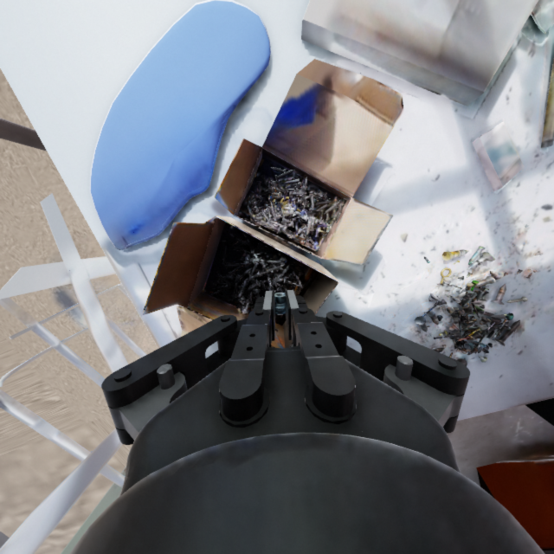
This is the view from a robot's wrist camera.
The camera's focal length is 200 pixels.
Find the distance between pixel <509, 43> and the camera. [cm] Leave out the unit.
15.5
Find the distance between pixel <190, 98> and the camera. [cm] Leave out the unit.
16.3
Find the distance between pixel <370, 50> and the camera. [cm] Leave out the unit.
15.7
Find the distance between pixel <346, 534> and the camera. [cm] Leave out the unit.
1.7
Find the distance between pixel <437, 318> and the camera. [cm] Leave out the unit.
23.4
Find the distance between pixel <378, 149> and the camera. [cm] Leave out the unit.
15.7
